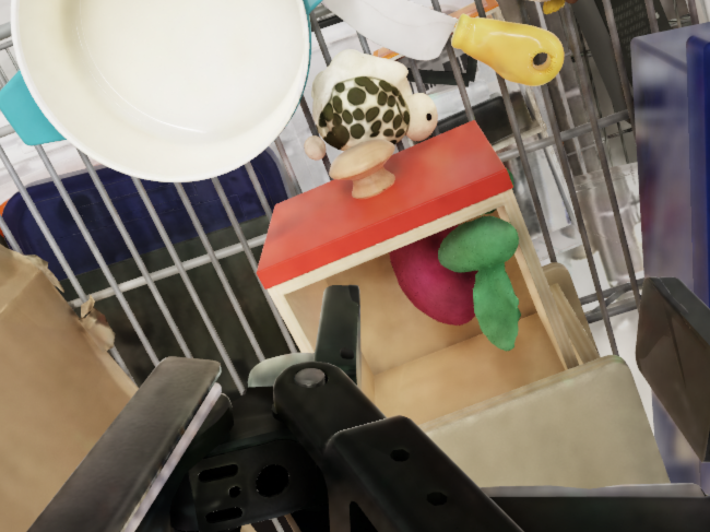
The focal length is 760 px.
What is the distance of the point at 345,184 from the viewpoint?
1.266 ft

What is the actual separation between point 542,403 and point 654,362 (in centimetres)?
18.7

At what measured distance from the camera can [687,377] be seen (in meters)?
0.14

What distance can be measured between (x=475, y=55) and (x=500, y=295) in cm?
12.5

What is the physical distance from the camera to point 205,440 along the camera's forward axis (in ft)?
0.37

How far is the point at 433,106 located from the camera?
0.38 m

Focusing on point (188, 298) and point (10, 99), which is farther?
point (188, 298)

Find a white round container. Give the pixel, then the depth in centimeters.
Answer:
[96, 25], 37.2 centimeters

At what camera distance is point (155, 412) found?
0.11 meters

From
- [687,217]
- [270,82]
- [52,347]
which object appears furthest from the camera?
[52,347]

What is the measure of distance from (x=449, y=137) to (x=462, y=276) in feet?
0.24

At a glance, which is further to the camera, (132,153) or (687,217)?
(132,153)

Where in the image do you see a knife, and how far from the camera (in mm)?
[409,18], 370 mm

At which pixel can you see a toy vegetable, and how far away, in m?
(473, 272), 0.360 m

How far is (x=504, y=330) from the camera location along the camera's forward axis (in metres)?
0.33

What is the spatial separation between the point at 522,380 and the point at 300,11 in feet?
0.68

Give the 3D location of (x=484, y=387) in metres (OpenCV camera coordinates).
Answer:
(0.067, 0.062, 0.394)

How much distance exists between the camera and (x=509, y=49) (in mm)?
367

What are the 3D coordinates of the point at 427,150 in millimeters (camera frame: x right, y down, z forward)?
(36, -58, 377)

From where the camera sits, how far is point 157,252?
81.5cm

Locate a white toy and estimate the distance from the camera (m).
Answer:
[365, 107], 0.366 m
